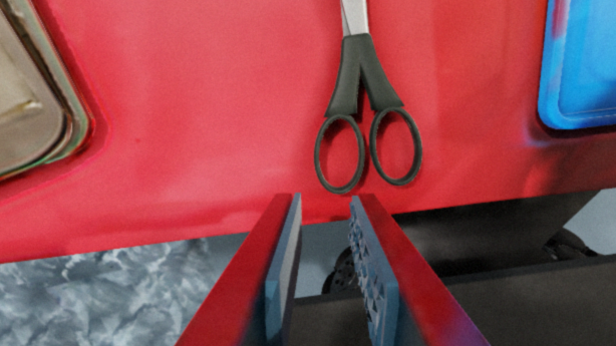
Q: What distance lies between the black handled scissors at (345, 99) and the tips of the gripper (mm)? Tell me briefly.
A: roughly 54 mm
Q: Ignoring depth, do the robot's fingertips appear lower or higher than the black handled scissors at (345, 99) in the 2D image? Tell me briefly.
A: The robot's fingertips are lower in the 2D image.
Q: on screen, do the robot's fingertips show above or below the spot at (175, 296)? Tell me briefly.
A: The robot's fingertips appear above the spot at (175, 296) in the picture.
